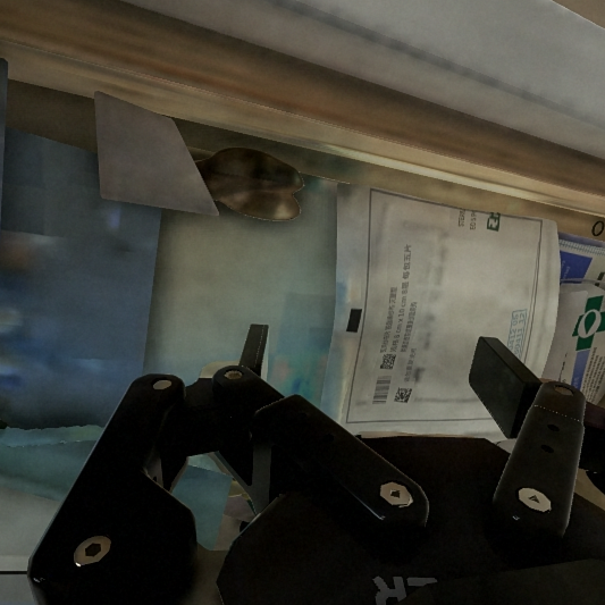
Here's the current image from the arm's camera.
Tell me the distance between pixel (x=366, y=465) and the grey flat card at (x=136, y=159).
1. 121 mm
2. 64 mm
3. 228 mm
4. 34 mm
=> 1
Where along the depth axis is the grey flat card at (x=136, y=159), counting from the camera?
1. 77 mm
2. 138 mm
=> 2
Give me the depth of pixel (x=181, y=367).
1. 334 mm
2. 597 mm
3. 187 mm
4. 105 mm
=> 3
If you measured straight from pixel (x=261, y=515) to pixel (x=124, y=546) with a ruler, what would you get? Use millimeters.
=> 23 mm
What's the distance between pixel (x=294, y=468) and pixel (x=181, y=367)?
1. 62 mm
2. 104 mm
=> 2
